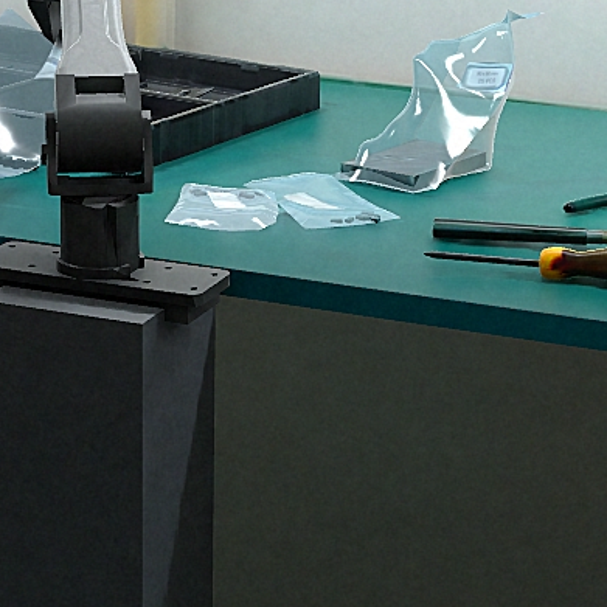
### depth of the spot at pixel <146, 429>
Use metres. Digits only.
1.65

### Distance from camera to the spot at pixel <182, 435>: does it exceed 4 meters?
No

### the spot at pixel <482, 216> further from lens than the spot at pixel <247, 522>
No

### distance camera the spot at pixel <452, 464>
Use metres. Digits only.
3.71

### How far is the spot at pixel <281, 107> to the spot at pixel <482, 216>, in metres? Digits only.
0.39

